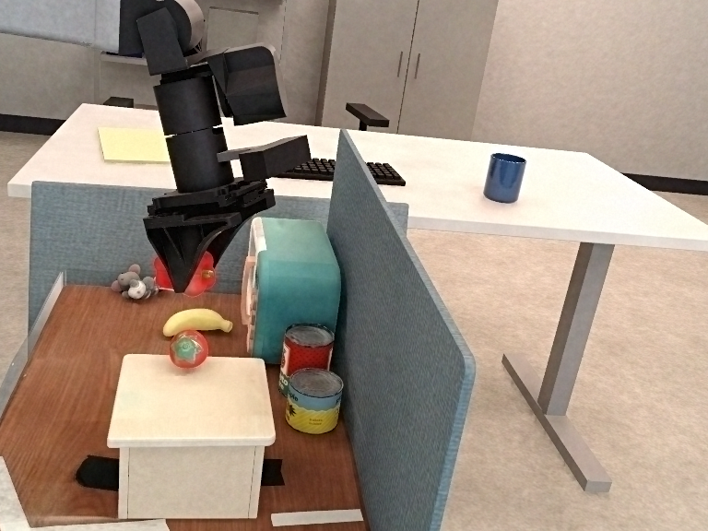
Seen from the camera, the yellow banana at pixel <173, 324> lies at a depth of 103.0 centimeters.
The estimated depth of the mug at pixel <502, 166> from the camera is 164.3 centimeters.
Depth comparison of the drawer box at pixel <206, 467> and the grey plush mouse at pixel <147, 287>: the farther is the grey plush mouse.
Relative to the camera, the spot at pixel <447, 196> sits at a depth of 166.5 centimeters.
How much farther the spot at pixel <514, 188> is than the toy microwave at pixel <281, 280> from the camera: 72.1 centimeters.
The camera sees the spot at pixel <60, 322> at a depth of 103.2 centimeters.
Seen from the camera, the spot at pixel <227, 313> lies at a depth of 112.6 centimeters.
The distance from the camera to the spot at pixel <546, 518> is 181.4 centimeters.
